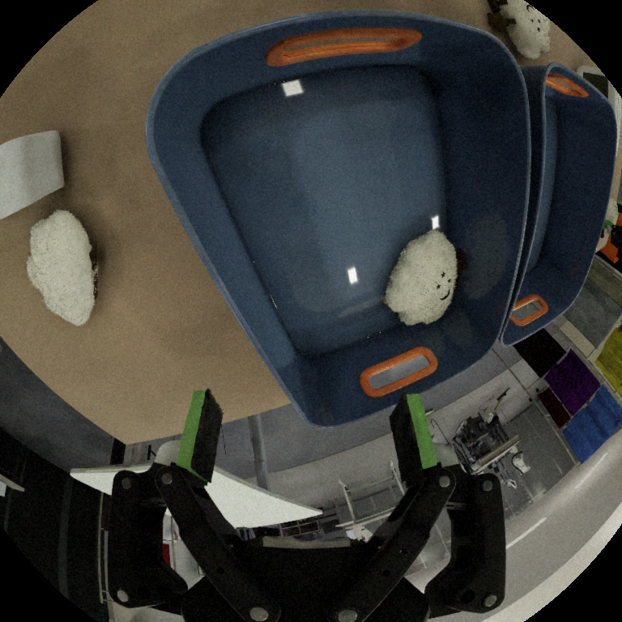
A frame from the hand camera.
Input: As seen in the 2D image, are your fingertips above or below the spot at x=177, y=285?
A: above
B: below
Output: B
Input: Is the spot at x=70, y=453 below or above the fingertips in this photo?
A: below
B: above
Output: A
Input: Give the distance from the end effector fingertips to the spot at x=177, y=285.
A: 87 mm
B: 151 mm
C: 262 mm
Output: B
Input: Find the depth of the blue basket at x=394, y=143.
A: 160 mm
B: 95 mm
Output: A
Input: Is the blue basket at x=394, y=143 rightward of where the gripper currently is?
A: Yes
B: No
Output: A
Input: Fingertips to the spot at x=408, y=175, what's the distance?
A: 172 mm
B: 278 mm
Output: A
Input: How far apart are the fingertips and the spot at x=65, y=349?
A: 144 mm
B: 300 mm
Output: B
